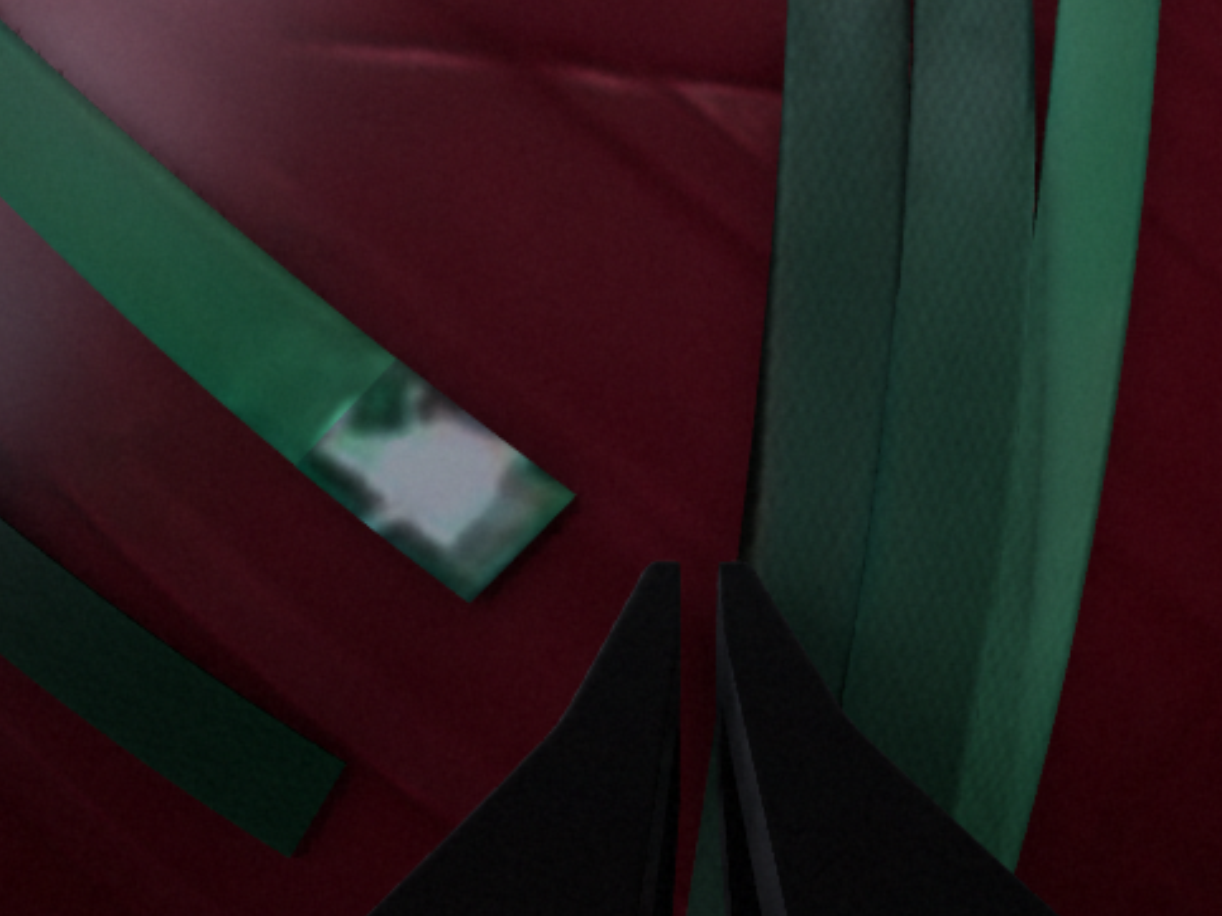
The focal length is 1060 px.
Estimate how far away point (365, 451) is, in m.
0.117
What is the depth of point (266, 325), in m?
0.117
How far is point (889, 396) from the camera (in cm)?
12.4
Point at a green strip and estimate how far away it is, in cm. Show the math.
Pixel: (828, 304)
Opposite edges: (764, 328), (892, 340)
Span in the image = sqrt((892 - 764)**2 + (340 - 328)**2) = 129 px
True span ~ 1.6 cm
Depth = focal length * true span / span in the image = 1060 * 1.6 / 129 = 13.1 cm
